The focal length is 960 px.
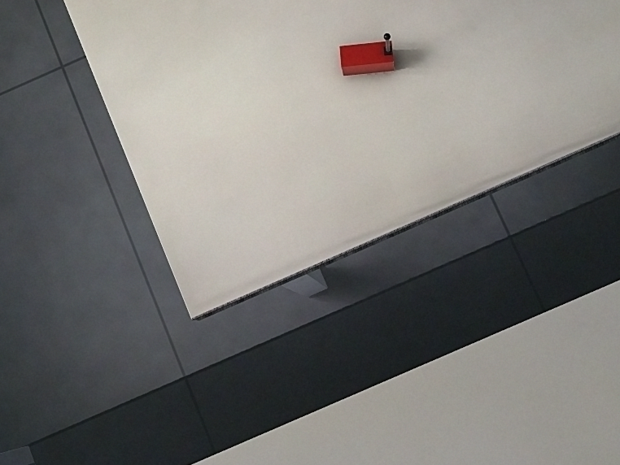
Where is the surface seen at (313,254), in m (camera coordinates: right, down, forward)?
(0.003, 0.020, 0.891)

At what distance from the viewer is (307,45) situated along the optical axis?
914 millimetres

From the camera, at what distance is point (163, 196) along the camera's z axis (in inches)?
35.90

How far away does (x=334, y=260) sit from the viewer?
2.949 feet

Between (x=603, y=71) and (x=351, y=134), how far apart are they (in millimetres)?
240

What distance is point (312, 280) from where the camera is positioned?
1.409 metres

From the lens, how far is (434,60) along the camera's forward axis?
2.952 ft

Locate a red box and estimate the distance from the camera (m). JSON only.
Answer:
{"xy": [362, 58], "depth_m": 0.876}

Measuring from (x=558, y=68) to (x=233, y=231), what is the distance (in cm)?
33.9

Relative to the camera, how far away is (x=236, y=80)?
0.917 m

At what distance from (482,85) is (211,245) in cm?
29.3

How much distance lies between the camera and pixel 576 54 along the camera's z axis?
886 millimetres

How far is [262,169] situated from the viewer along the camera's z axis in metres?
0.905

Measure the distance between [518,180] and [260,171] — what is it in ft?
0.789

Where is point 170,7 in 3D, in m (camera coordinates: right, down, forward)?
(-0.136, -0.218, 0.933)
